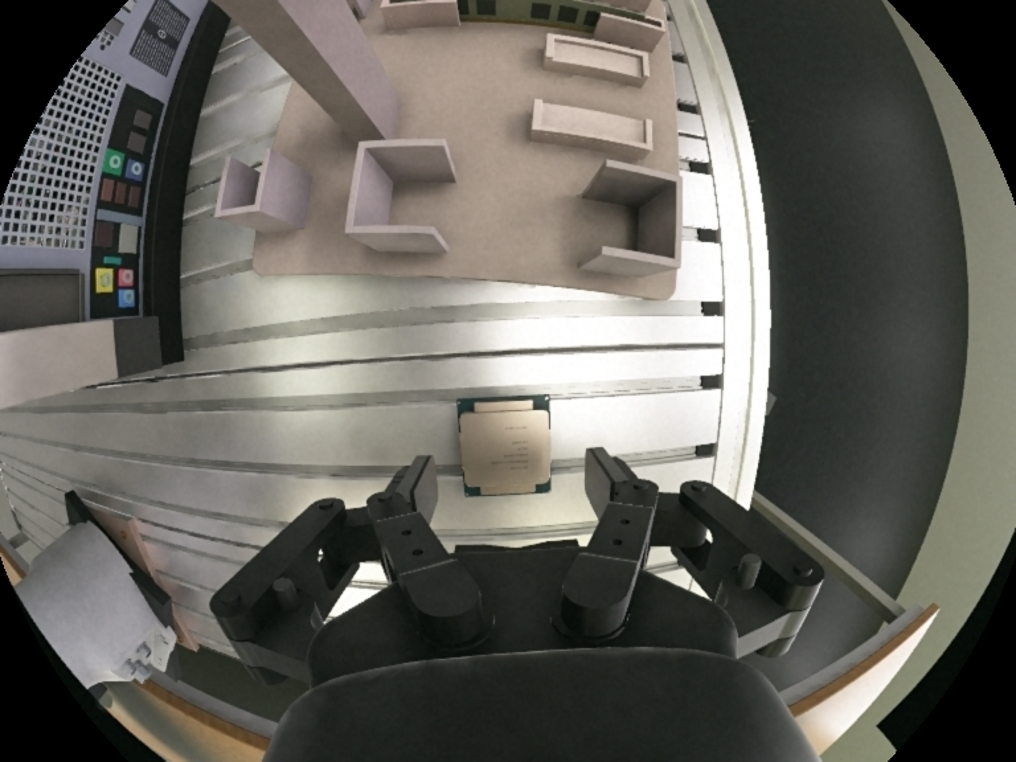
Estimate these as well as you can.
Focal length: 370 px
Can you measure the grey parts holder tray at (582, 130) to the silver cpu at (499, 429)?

5.8 inches.

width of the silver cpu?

1.7 inches.

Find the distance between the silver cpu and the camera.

6.9 inches.

